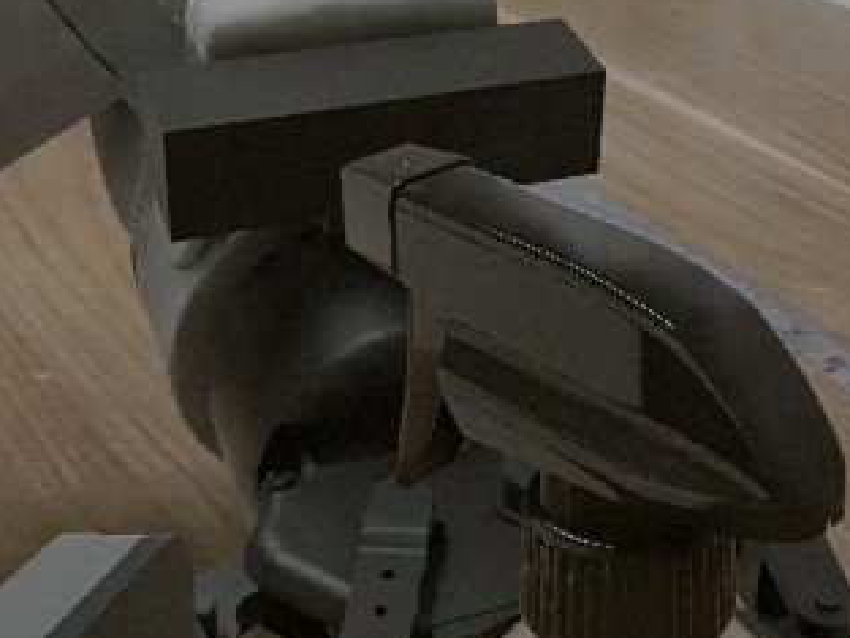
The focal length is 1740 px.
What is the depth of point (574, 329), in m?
0.239
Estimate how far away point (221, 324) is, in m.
0.376
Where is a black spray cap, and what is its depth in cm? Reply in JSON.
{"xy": [682, 405], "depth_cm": 22.8}
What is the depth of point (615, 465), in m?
0.232
